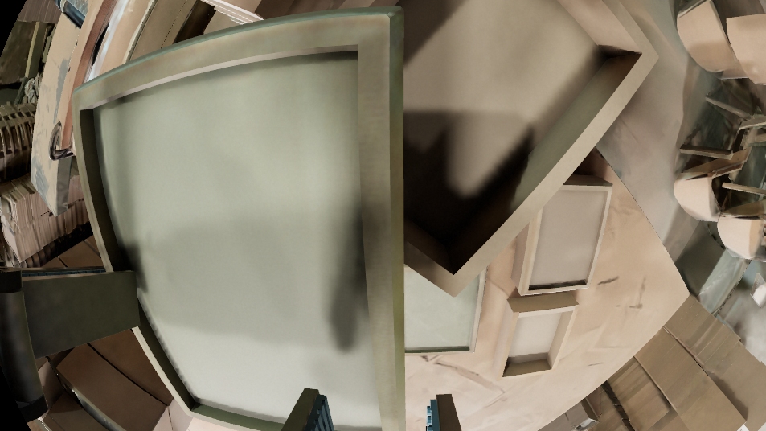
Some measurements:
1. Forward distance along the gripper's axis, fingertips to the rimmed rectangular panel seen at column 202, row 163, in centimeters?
0.8 cm
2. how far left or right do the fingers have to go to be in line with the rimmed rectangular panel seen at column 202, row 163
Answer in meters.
Left: 0.051 m
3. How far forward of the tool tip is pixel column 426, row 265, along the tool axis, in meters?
0.071 m
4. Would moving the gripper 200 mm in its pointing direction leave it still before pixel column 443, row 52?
No
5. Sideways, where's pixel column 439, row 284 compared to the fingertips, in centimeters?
Right: 2.5 cm
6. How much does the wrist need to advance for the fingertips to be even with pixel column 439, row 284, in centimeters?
7.3 cm
